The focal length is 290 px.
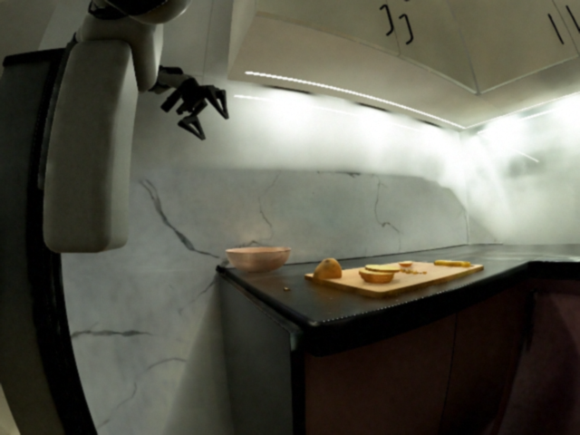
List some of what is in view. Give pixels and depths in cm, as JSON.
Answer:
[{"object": "light brown whole potato", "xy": [329, 266], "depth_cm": 52.5}, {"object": "light pink bowl", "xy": [249, 263], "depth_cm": 66.7}]

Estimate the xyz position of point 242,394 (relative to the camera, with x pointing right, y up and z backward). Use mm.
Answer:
(-111, -414, -574)

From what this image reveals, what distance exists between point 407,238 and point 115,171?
1.042 m

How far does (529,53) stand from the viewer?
0.612 m

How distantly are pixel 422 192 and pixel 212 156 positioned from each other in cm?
86.7

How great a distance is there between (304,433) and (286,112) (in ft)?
2.887

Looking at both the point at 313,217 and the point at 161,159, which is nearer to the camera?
the point at 161,159

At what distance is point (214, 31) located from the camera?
825 mm

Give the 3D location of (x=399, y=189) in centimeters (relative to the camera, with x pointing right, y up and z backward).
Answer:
(43.6, 11.0, -108.2)

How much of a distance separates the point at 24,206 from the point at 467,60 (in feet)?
4.384

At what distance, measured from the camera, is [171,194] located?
0.758 metres

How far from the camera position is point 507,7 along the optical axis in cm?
63.3

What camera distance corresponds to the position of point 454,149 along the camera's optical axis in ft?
4.150

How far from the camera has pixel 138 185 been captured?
0.722 m

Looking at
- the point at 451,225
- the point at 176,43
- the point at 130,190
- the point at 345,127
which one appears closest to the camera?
the point at 130,190

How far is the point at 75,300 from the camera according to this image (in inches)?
24.54

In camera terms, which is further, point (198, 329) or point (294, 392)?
point (198, 329)

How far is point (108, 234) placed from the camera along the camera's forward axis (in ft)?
0.932
